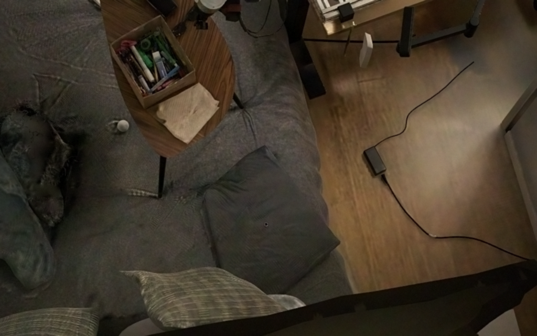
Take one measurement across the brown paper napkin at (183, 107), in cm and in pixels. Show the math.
Real span ~ 18.9 cm
Opposite edges: (166, 127), (203, 86)
Apparent span = sqrt((203 - 166)**2 + (127 - 86)**2) = 55 px
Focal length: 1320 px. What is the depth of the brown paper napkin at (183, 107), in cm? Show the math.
Depth = focal length * real span / apparent span = 1320 * 18.9 / 55 = 453.6 cm
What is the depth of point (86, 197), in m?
4.772
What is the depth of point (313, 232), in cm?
477.4
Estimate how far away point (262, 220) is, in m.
4.763
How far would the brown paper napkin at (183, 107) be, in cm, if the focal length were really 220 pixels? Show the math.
Depth = focal length * real span / apparent span = 220 * 18.9 / 55 = 75.6 cm
